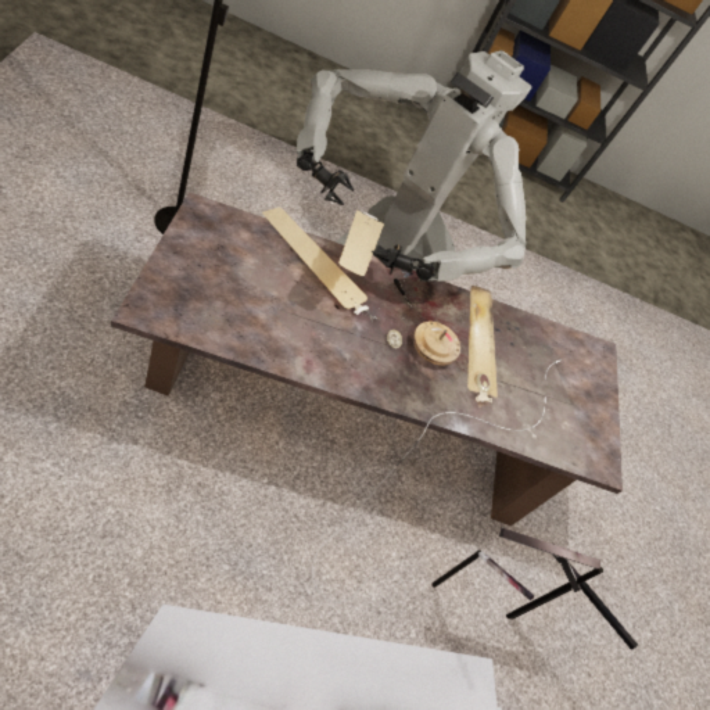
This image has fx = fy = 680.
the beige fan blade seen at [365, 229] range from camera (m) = 2.8
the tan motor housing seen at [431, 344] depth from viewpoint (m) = 2.6
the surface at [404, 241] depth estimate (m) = 3.3
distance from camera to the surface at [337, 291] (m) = 2.7
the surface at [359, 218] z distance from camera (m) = 2.8
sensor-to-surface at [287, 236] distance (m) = 2.8
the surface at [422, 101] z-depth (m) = 2.9
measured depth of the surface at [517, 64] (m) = 2.8
